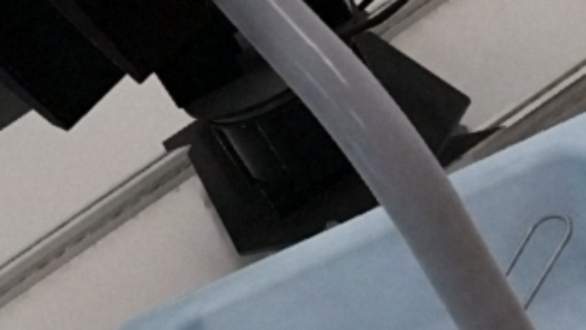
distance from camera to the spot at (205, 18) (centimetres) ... 36.0
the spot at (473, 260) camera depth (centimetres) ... 37.5
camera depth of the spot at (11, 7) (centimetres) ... 40.0
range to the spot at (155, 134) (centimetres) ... 104.3
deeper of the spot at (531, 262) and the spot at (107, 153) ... spot at (107, 153)
